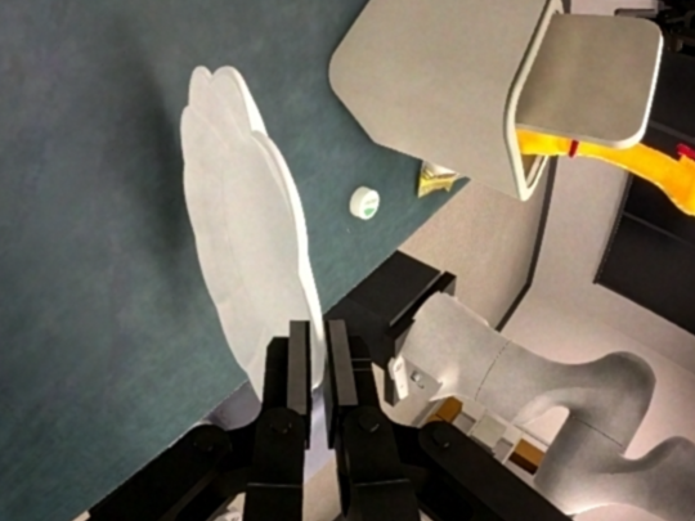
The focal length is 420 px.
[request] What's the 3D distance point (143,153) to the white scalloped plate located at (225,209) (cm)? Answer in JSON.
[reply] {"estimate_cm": 7}
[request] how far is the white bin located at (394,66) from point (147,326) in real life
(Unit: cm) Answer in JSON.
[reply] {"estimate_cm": 27}
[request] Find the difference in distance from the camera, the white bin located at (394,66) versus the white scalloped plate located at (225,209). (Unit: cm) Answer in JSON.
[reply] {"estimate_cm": 6}
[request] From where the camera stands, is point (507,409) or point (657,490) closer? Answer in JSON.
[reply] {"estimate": "point (657,490)"}
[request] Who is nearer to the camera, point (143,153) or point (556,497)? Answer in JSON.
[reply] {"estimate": "point (143,153)"}
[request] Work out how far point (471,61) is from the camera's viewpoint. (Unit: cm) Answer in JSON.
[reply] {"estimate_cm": 26}
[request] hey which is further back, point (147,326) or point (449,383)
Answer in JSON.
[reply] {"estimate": "point (449,383)"}
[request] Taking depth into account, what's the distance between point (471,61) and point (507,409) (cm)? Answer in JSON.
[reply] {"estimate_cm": 48}
